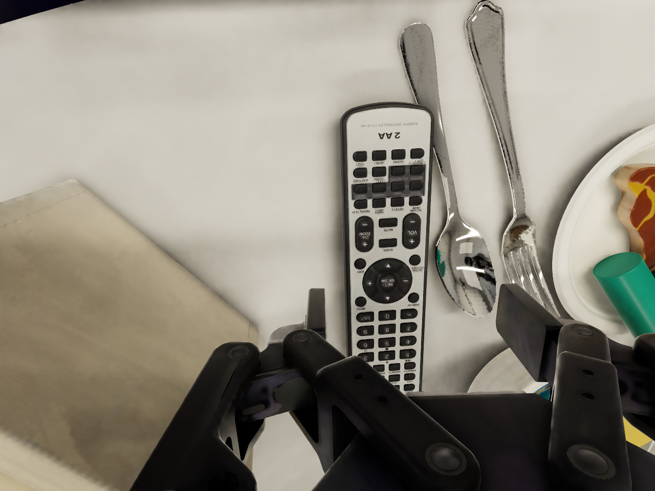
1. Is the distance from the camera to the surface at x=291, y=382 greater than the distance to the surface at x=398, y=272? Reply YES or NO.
NO.
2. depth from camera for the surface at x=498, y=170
9.5 inches.
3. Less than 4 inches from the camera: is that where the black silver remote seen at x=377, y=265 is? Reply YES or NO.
NO.
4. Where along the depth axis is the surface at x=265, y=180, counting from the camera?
8.8 inches.
